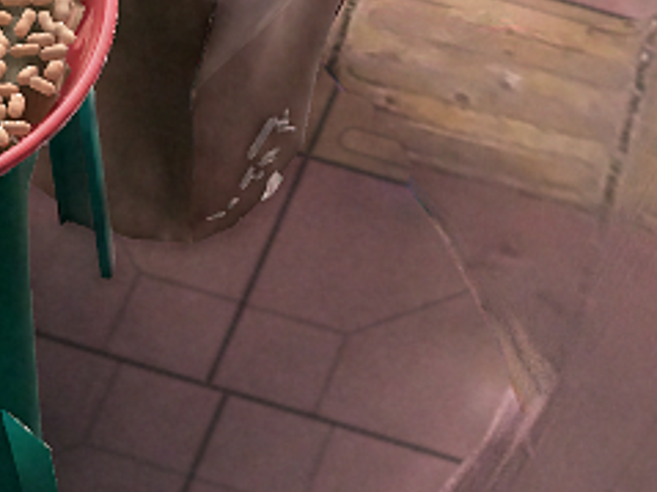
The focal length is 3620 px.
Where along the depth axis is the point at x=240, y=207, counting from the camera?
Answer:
3.54 m
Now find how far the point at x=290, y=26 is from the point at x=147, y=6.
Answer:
0.20 m
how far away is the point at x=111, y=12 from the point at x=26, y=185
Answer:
0.16 m
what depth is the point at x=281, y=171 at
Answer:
3.59 m
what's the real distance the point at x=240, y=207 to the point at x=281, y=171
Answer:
0.07 m
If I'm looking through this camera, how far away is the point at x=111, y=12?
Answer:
3.04 m
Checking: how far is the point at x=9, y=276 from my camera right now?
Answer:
3.09 m
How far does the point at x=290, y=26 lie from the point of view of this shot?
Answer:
3.48 m
